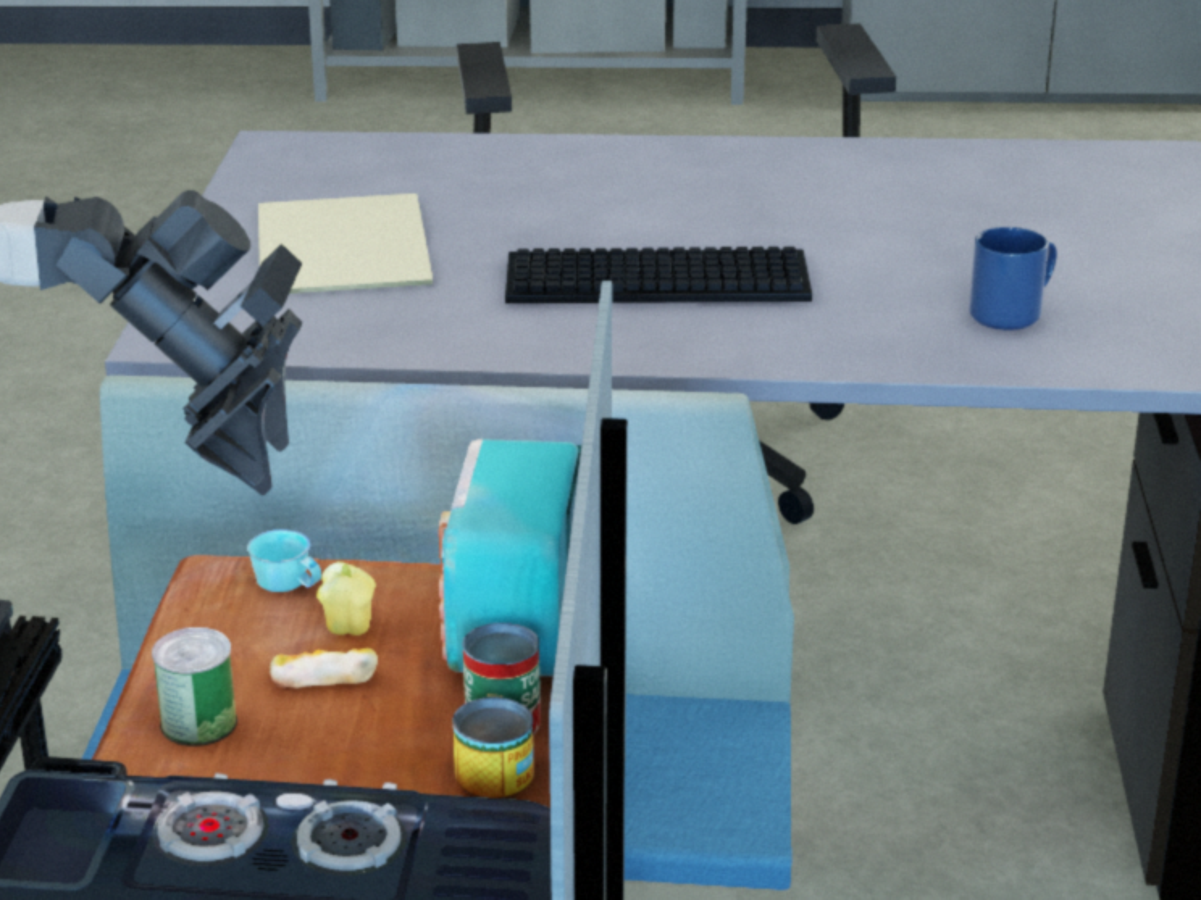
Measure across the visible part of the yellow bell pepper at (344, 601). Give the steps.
Physical size ≈ 6.8 cm
Opposite edges: (339, 633), (350, 564)
Apparent size = √((350 - 339)² + (633 - 564)²) = 70 px
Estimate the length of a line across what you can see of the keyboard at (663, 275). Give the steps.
Physical size ≈ 35.7 cm
Opposite edges: (506, 275), (808, 275)
Apparent size = 808 - 506 = 302 px
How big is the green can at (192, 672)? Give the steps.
Physical size ≈ 10.5 cm
Opposite edges: (189, 627), (199, 746)
Apparent size = √((199 - 189)² + (746 - 627)²) = 119 px
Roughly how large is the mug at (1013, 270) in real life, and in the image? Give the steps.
Physical size ≈ 12.2 cm
Opposite edges: (1008, 330), (1017, 227)
Apparent size = √((1017 - 1008)² + (330 - 227)²) = 103 px
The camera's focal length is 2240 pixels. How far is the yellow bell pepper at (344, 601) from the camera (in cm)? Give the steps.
Depth = focal length · physical size / apparent size = 2240 · 6.8 / 70 = 217.6 cm
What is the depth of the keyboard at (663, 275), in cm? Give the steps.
Depth = focal length · physical size / apparent size = 2240 · 35.7 / 302 = 264.8 cm
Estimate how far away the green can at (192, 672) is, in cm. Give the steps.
Depth = focal length · physical size / apparent size = 2240 · 10.5 / 119 = 197.6 cm
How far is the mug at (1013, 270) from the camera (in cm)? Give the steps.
Depth = focal length · physical size / apparent size = 2240 · 12.2 / 103 = 265.3 cm
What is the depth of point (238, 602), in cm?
216.0
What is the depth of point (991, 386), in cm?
242.0
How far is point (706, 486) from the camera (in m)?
2.233
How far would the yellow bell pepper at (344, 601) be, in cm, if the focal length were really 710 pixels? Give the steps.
Depth = focal length · physical size / apparent size = 710 · 6.8 / 70 = 69.0 cm
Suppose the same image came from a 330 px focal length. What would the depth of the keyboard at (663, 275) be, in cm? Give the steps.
Depth = focal length · physical size / apparent size = 330 · 35.7 / 302 = 39.0 cm
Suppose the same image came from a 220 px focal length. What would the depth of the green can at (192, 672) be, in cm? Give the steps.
Depth = focal length · physical size / apparent size = 220 · 10.5 / 119 = 19.4 cm
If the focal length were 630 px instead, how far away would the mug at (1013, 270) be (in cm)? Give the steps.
Depth = focal length · physical size / apparent size = 630 · 12.2 / 103 = 74.6 cm
